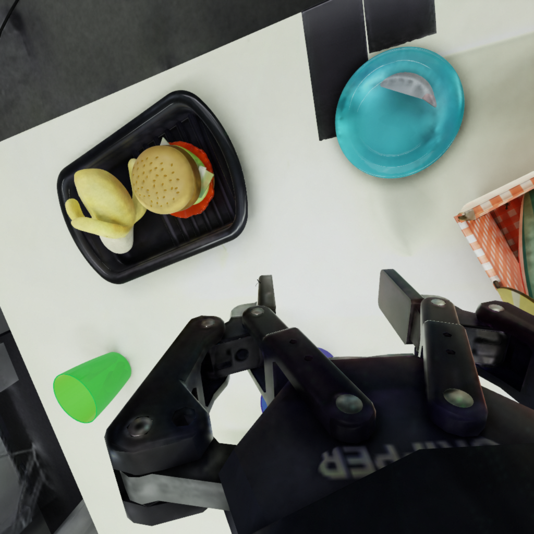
wrist-cam end effector alignment to pixel (162, 320)	170 mm left / 160 mm down.
the teal plate located at (389, 129) left-right relation to gripper	Right.
claw tip to the banana plushie located at (100, 195) distance	261 mm.
delta to the toy burger located at (182, 185) (gripper frame)	107 mm left / 32 mm up / 158 mm forward.
fingers to the teal plate located at (389, 129) forward along the gripper's axis	145 mm.
the teal plate located at (389, 129) offset above or below gripper aim (wrist camera)	81 mm up.
